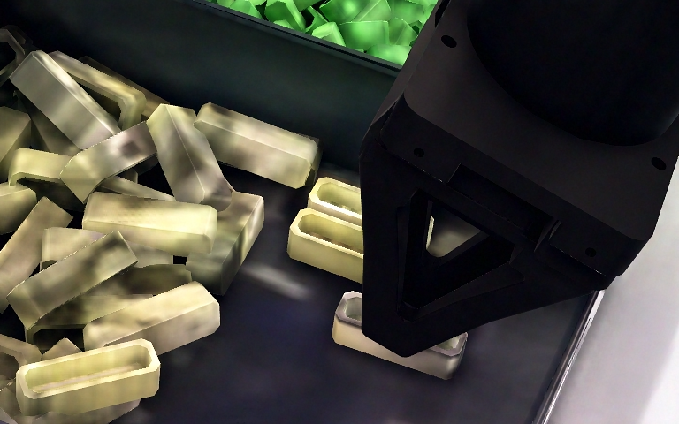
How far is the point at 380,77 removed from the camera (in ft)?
2.015

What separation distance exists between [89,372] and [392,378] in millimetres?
84

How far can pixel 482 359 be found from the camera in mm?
594

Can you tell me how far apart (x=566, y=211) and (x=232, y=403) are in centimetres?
12.9

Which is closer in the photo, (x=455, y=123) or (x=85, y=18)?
(x=455, y=123)

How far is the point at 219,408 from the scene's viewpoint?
1.879ft

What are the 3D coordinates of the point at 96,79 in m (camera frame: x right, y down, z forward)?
(-0.070, -0.039, 0.629)

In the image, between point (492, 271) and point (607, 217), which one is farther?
point (492, 271)

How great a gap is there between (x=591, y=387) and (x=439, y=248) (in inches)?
2.45

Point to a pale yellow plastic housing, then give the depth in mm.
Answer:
(341, 247), 603 mm

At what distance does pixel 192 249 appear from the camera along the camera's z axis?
1.941 feet

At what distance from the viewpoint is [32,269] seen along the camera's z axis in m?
0.586

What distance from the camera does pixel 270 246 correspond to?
61.5cm

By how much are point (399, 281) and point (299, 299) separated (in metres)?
0.050

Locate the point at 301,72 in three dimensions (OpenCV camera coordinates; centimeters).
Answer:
(-1.1, -4.0, 62.4)

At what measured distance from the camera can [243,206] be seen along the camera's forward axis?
0.608 metres

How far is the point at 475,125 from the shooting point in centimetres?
48.9

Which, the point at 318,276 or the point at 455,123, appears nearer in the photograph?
the point at 455,123
